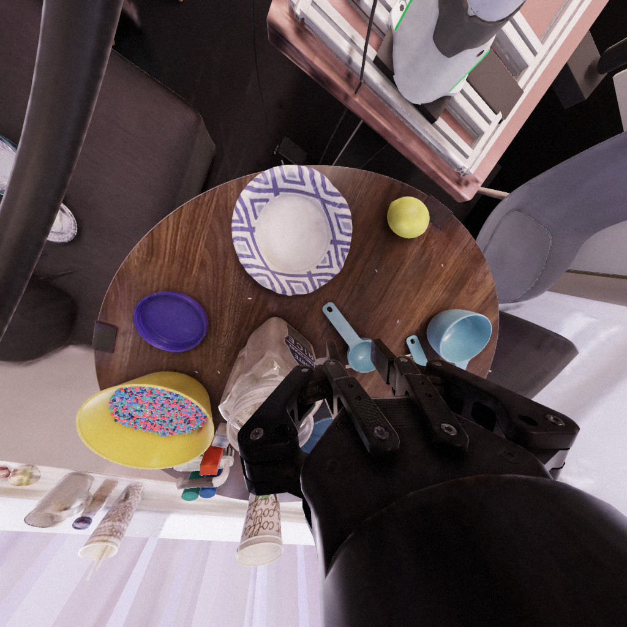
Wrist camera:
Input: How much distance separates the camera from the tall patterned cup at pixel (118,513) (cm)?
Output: 58.2
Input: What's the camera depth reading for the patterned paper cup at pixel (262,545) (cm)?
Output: 38.8
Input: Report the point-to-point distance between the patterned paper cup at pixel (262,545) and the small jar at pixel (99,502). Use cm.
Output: 61.3
